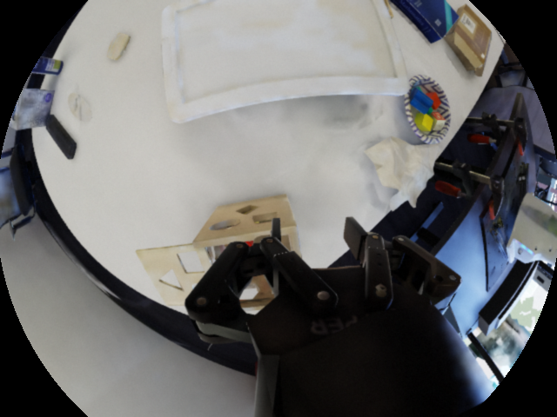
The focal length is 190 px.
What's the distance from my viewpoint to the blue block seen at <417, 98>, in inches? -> 10.2 inches
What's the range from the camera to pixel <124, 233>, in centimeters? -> 38.1 centimeters
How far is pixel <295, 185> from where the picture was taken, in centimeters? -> 36.4 centimeters
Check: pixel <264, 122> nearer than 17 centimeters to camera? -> no
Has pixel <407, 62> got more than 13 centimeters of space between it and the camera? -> yes
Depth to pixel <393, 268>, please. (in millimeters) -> 115 millimeters
